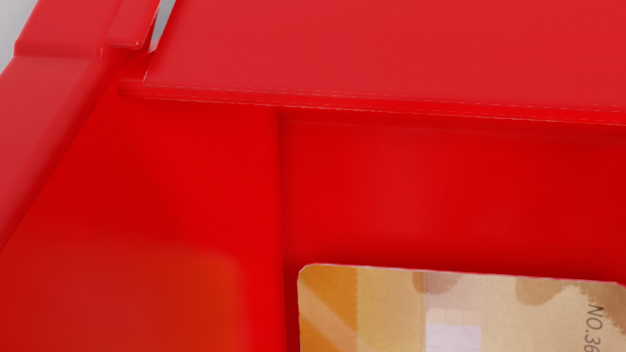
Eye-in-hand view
Question: Find the depth of the spot at pixel 128,36. [metres]
Answer: 0.077

Question: The spot at pixel 93,162 is how far from the camera? [metres]
Answer: 0.075

Question: Looking at this photo, would you say the spot at pixel 130,271 is nearer to the camera than the spot at pixel 438,293? (yes/no)
Answer: Yes.

Question: Give an estimate of the distance between the spot at pixel 438,293 and the spot at pixel 130,271. [metres]
Answer: 0.050

